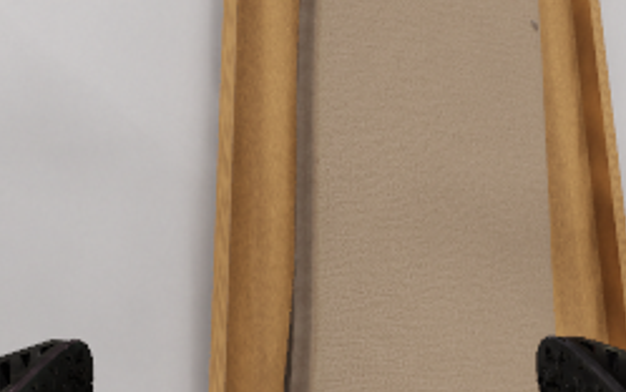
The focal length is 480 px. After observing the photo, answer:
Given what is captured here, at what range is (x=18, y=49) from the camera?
301 mm

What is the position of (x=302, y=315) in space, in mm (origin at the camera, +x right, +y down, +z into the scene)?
(-6, 69, 263)

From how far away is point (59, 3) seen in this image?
1.029 ft

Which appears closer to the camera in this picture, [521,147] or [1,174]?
[1,174]

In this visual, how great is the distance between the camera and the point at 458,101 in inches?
12.46

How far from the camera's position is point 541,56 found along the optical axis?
0.352 metres

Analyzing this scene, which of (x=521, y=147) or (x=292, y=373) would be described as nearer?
(x=292, y=373)

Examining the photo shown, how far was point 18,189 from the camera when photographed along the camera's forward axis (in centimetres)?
27.7

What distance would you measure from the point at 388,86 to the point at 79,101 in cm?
19.0

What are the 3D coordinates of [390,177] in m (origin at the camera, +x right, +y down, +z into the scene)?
(0.048, -0.009, 0.294)

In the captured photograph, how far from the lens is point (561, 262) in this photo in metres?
0.309

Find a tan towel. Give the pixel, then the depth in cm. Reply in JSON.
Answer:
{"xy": [380, 350], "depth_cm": 26.0}

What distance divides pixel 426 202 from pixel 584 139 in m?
0.137

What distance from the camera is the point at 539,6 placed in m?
0.364

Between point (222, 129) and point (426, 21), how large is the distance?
6.13 inches

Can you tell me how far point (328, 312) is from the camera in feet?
0.868

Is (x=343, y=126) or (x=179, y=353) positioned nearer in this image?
(x=179, y=353)

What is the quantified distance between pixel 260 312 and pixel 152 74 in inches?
6.48
